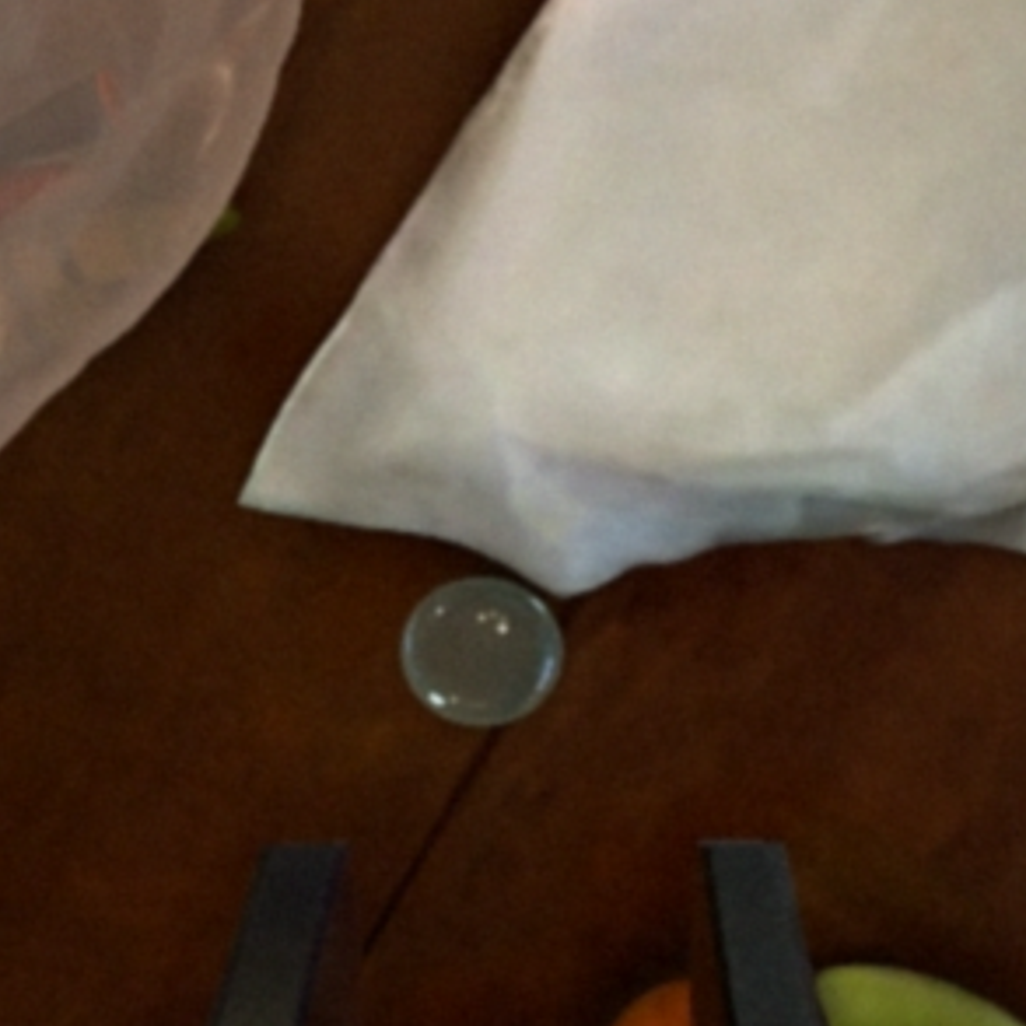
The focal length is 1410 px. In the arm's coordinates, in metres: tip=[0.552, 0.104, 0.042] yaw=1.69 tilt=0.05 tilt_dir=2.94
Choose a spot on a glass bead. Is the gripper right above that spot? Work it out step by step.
Glass bead: pixel (520, 649)
Spot straight below the gripper: (528, 669)
Offset right in the image ≈ -0.002 m
Offset up in the image ≈ 0.003 m
Image right, in the arm's axes = (cos(yaw), sin(yaw)) = (cos(1.69), sin(1.69)) = (-0.119, 0.993)
Image up, in the arm's axes = (-sin(yaw), cos(yaw)) = (-0.993, -0.119)
Move = offset right * image right + offset up * image up = -0.002 * (-0.119, 0.993) + 0.003 * (-0.993, -0.119) = (-0.003, -0.002) m
Target = tip + move = (0.552, 0.104) + (-0.003, -0.002) = (0.549, 0.102) m
Distance to move = sqrt((-0.003)^2 + (-0.002)^2) = 0.004 m
Lined up (within 0.02 m)? 0.004 < 0.02, so yes
